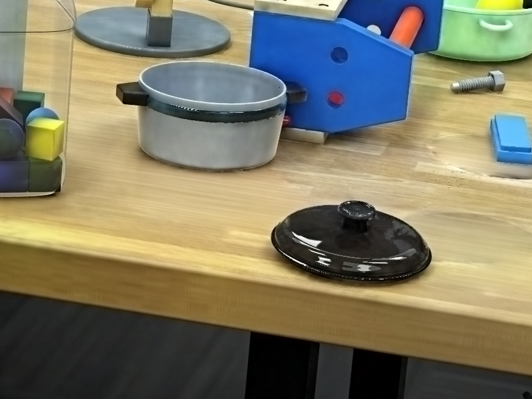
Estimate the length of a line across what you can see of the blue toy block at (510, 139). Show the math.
Physical size ≈ 3.3 cm
Opposite edges: (493, 143), (530, 136)
Size in the image = √((530 − 493)² + (143 − 136)²) = 38 px
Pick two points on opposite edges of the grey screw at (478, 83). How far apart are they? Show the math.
Physical size ≈ 5.3 cm
Opposite edges: (450, 87), (504, 80)
Size in the image = √((504 − 450)² + (87 − 80)²) = 54 px
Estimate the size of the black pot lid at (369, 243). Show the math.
Physical size ≈ 12.2 cm
Opposite edges: (273, 228), (431, 254)
Size in the image = √((431 − 273)² + (254 − 228)²) = 160 px
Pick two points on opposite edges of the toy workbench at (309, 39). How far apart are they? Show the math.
Physical size ≈ 14.2 cm
Opposite edges: (251, 32), (417, 53)
Size in the image = √((417 − 251)² + (53 − 32)²) = 167 px
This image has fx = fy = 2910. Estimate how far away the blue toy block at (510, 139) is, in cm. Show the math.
Depth = focal length × physical size ÷ size in the image = 2910 × 3.3 ÷ 38 = 252.7 cm
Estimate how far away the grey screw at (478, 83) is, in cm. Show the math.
Depth = focal length × physical size ÷ size in the image = 2910 × 5.3 ÷ 54 = 285.6 cm
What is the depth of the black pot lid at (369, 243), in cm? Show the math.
Depth = focal length × physical size ÷ size in the image = 2910 × 12.2 ÷ 160 = 221.9 cm
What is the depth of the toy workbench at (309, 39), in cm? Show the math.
Depth = focal length × physical size ÷ size in the image = 2910 × 14.2 ÷ 167 = 247.4 cm
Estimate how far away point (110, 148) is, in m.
2.434
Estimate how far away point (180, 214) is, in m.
2.292
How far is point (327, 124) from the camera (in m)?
2.493
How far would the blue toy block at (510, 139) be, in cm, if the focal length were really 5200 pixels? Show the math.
Depth = focal length × physical size ÷ size in the image = 5200 × 3.3 ÷ 38 = 451.6 cm
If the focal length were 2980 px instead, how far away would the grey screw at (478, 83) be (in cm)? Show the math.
Depth = focal length × physical size ÷ size in the image = 2980 × 5.3 ÷ 54 = 292.5 cm
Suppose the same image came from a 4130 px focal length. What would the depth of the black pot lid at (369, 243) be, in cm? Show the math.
Depth = focal length × physical size ÷ size in the image = 4130 × 12.2 ÷ 160 = 314.9 cm
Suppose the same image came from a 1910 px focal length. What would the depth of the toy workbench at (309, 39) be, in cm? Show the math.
Depth = focal length × physical size ÷ size in the image = 1910 × 14.2 ÷ 167 = 162.4 cm
